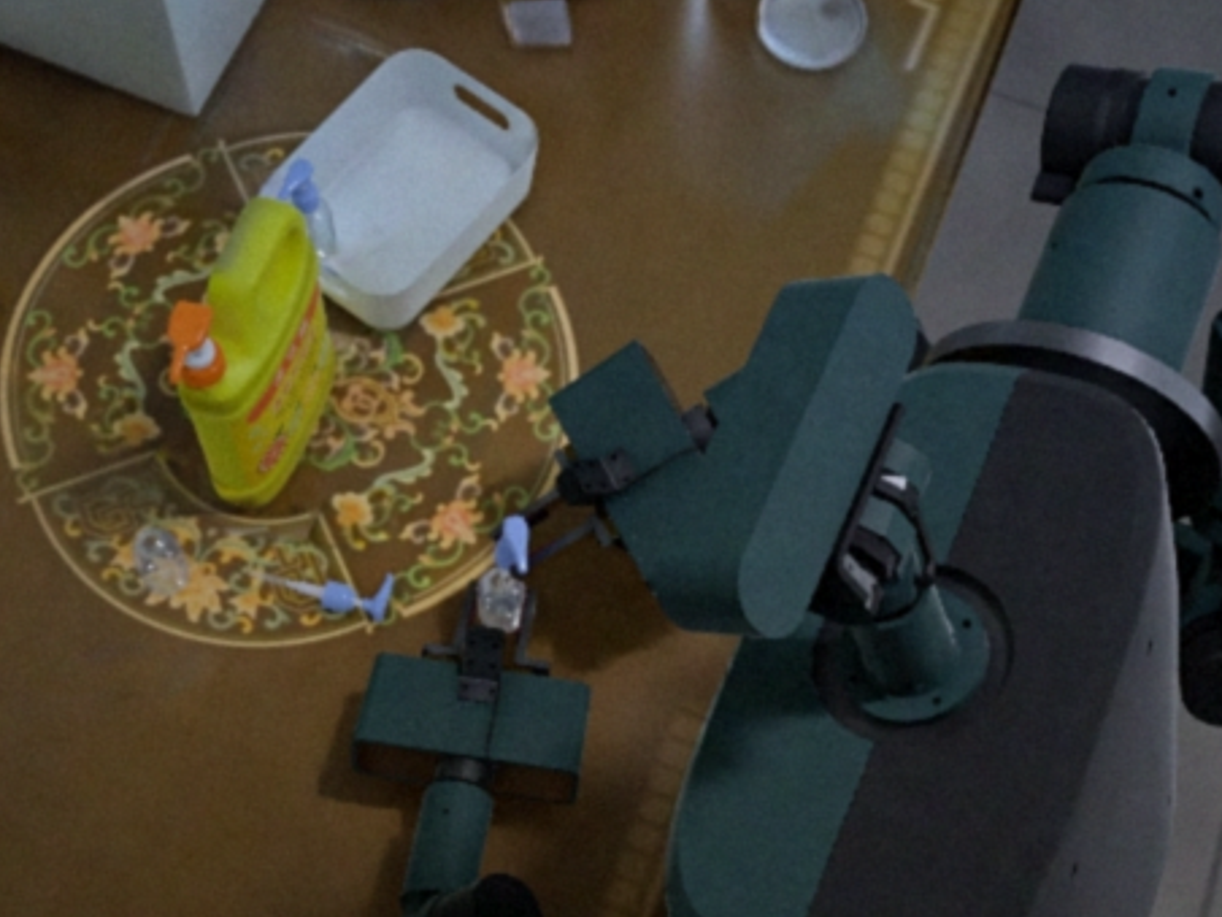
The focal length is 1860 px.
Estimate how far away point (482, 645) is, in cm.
126.3
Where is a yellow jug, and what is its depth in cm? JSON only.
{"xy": [247, 453], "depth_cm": 130.7}
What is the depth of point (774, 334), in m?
0.722
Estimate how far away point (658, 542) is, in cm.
122.2
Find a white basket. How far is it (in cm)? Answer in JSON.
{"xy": [455, 169], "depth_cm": 151.6}
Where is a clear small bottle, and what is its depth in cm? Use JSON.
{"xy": [158, 561], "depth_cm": 131.8}
